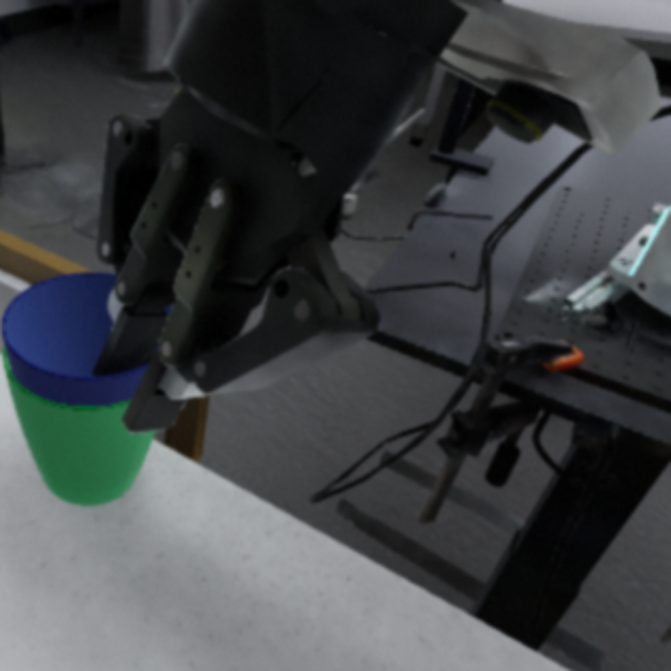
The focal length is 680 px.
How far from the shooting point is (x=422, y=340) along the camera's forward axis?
728 mm

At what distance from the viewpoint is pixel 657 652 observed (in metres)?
1.430

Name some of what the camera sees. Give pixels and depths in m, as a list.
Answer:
- green cup [82, 441]: 0.273 m

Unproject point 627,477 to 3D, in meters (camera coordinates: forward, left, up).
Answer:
(0.812, -0.269, -0.139)

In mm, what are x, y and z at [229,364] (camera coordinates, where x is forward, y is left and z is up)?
(211, 37, -8)

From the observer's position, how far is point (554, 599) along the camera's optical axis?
0.932m

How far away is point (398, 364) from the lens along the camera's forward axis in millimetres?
1934

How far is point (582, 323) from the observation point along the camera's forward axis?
777 millimetres

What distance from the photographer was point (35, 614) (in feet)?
0.883

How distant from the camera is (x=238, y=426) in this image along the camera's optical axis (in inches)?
63.12

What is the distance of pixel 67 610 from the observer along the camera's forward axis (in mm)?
275
